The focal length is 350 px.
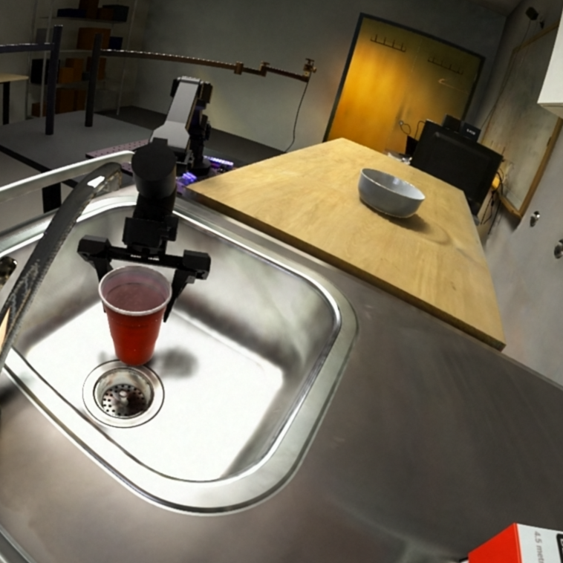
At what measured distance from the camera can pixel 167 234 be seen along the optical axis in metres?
0.408

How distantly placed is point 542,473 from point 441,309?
0.998ft

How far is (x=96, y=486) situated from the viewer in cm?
20.8

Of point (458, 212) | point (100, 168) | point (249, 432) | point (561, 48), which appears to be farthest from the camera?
point (458, 212)

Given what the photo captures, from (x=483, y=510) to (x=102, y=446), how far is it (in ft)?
1.188

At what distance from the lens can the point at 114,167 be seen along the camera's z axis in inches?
13.30

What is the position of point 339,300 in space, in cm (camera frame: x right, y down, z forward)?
(8.0, 2.6, 48.9)

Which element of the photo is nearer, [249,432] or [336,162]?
[249,432]

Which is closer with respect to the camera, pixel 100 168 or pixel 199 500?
pixel 199 500

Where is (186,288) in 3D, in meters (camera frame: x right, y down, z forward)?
(-0.168, 0.013, 0.612)

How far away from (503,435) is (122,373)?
0.526 metres

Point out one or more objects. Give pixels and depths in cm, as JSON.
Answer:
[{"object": "sink strainer", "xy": [113, 393], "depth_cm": 45.8}, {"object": "bowl", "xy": [391, 198], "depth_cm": 78.8}, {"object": "red cup", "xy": [125, 306], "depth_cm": 47.8}]

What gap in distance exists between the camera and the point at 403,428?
0.337 metres

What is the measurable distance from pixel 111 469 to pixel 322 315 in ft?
1.129

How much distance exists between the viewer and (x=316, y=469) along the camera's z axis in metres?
0.277

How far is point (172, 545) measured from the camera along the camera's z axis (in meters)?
0.192

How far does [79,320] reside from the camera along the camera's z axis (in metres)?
0.508

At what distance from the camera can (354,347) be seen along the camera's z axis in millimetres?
421
